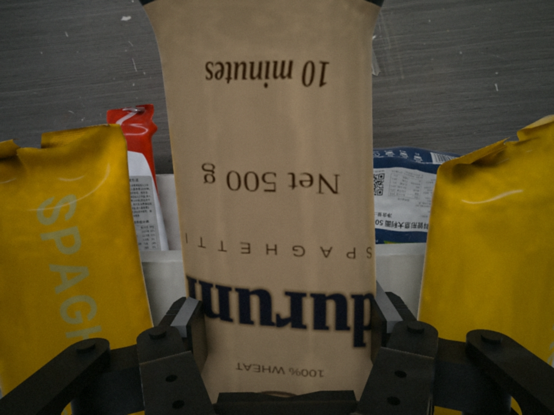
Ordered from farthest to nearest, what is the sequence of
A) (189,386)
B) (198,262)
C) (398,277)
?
(398,277)
(198,262)
(189,386)

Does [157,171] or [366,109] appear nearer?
[366,109]

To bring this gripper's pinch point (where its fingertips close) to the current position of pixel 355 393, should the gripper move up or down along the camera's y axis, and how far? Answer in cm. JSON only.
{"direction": "down", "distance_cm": 2.6}

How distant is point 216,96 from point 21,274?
110 mm

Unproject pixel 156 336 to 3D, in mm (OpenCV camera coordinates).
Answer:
(-35, 37, 106)

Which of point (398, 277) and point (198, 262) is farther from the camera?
point (398, 277)

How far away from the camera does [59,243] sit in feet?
0.478

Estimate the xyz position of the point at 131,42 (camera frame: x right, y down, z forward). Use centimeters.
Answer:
(-19.0, -21.5, 48.3)

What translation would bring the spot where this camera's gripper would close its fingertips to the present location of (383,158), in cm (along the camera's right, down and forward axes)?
(10.6, -9.1, 23.0)

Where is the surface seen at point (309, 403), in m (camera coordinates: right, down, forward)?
(0.007, 0.042, 0.080)

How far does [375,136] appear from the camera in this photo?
0.507 metres

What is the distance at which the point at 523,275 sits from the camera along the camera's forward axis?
13.7 cm

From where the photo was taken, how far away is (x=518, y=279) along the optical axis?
0.138 metres

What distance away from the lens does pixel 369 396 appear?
2.86 inches

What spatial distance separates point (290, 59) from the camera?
0.339 ft

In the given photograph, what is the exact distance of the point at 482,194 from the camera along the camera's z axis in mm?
135

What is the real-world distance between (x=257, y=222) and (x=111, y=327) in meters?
0.090

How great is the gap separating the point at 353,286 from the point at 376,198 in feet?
0.944

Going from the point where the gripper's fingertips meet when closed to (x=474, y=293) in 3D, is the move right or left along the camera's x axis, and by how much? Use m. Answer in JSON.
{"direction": "right", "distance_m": 0.072}

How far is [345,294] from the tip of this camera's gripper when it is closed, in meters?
0.037

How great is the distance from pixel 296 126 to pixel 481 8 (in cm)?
49.6

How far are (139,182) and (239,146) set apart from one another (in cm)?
33.7

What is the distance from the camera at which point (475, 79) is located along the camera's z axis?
48.8cm

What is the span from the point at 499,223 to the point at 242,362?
0.105m

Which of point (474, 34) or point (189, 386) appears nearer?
point (189, 386)

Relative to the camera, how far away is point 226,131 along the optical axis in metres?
0.113

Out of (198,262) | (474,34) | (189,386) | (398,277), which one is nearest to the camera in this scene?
(189,386)
